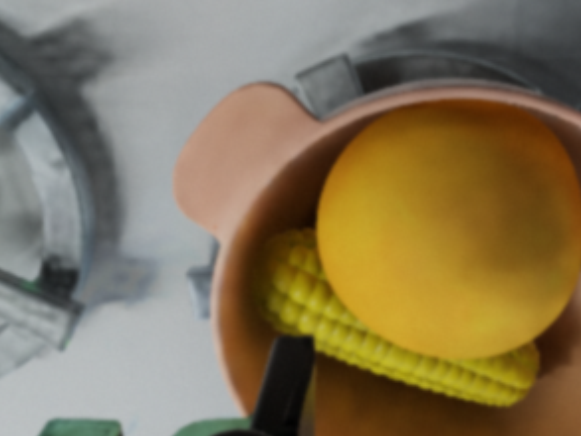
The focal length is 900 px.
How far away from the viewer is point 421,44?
277mm

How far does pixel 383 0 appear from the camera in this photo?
27.4 centimetres

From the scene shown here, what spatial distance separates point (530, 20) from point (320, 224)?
4.04 inches

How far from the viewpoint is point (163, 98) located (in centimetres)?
28.9

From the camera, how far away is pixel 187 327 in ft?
1.033

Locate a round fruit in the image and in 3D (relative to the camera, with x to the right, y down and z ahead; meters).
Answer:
(447, 213), at (0.034, -0.001, 0.195)

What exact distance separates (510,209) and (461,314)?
0.026 m

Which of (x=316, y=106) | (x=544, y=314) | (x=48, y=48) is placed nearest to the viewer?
(x=544, y=314)

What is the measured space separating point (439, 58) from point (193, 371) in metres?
0.139

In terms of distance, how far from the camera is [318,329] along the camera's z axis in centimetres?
23.7

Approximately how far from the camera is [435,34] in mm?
275

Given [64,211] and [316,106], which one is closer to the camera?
[316,106]

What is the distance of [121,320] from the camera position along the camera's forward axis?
1.036 ft

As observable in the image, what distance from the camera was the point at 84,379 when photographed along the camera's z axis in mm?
325

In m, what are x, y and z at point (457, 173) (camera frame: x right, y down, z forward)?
(0.036, -0.010, 0.197)

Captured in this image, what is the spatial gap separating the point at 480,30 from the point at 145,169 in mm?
114

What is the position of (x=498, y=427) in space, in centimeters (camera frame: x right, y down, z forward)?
(6.2, 6.2, 26.2)
